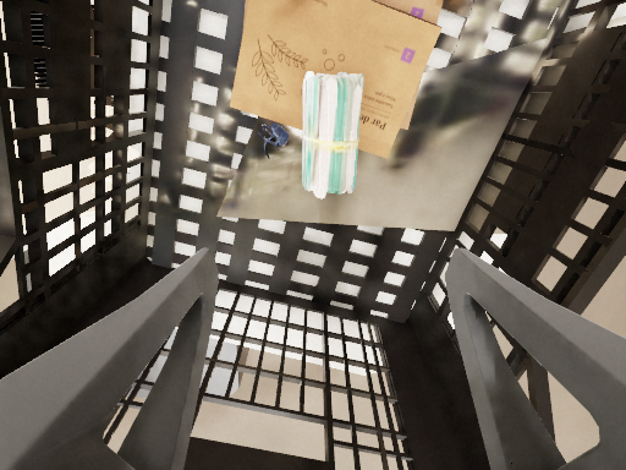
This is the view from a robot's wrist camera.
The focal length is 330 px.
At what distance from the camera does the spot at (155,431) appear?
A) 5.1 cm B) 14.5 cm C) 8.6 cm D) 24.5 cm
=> C
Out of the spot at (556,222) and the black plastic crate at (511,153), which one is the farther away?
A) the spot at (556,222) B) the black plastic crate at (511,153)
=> B
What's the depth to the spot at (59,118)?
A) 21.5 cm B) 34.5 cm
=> A
